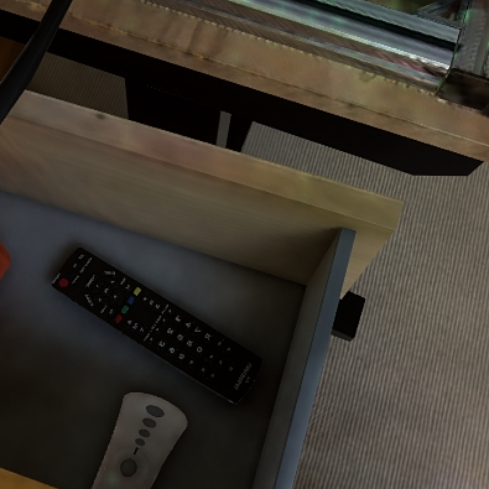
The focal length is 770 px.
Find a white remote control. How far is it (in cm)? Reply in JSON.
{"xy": [115, 479], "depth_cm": 64.9}
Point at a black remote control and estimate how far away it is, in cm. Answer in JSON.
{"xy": [81, 275], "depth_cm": 73.4}
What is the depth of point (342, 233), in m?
0.60
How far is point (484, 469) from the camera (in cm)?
117.3
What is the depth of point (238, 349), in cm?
69.8
